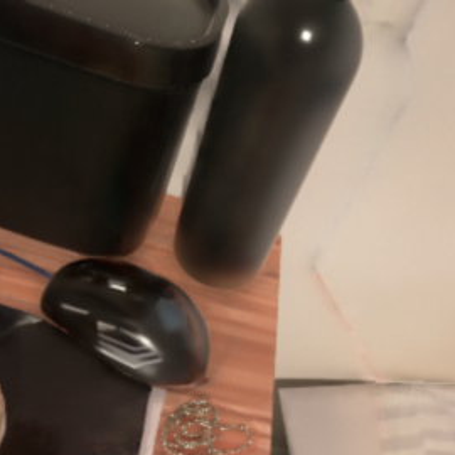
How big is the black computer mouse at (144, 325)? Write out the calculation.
Physical size ~ 12.4 cm
Endpoints: (60, 269), (207, 367)
Size in the image = sqrt((207 - 60)**2 + (367 - 269)**2) = 177 px
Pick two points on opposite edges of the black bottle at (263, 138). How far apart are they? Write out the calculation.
Physical size ~ 7.8 cm
Endpoints: (205, 122), (316, 154)
Size in the image = sqrt((316 - 205)**2 + (154 - 122)**2) = 116 px
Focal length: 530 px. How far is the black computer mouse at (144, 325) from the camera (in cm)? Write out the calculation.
Depth = focal length * physical size / size in the image = 530 * 12.4 / 177 = 37.1 cm
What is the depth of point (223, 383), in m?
0.391
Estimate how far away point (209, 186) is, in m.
0.378
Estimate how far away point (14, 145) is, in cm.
34.9
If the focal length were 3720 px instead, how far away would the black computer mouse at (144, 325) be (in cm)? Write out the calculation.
Depth = focal length * physical size / size in the image = 3720 * 12.4 / 177 = 260.6 cm
